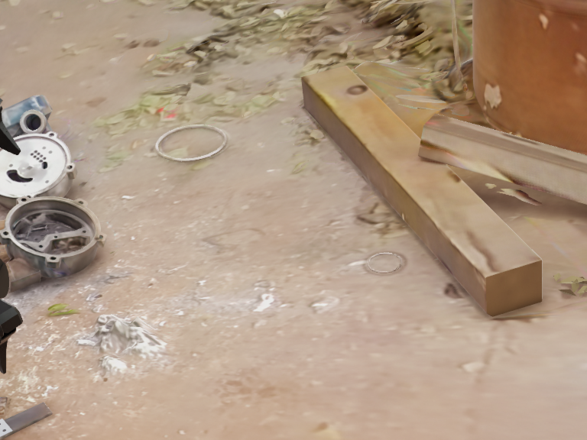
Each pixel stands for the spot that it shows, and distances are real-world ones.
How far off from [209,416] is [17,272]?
1.663 ft

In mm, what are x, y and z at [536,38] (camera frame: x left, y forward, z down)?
(-441, 2520, -329)

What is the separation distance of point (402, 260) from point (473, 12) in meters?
0.623

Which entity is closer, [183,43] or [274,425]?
[274,425]

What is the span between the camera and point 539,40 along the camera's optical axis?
2.517 meters

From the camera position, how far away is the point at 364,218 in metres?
2.483

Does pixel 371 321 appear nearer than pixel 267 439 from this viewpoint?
No

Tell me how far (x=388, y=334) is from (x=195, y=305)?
33.6 cm

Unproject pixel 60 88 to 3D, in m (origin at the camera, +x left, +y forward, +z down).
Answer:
(0.510, 3.043, -0.287)

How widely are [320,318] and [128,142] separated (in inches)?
29.52

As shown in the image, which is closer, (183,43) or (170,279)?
(170,279)

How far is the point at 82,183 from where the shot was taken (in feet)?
8.798

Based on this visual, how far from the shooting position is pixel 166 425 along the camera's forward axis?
2048 mm

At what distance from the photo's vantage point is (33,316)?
91.22 inches

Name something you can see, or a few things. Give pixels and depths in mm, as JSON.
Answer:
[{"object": "weathered wooden plank", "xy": [572, 169], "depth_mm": 2368}, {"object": "long wooden beam", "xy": [482, 262], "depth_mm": 2190}, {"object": "flat grey metal bar", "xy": [27, 417], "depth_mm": 2086}, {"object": "round metal housing", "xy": [56, 241], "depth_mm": 2445}]

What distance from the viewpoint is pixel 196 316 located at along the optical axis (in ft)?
7.469

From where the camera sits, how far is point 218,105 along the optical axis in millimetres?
2903

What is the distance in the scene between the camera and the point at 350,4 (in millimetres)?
3274
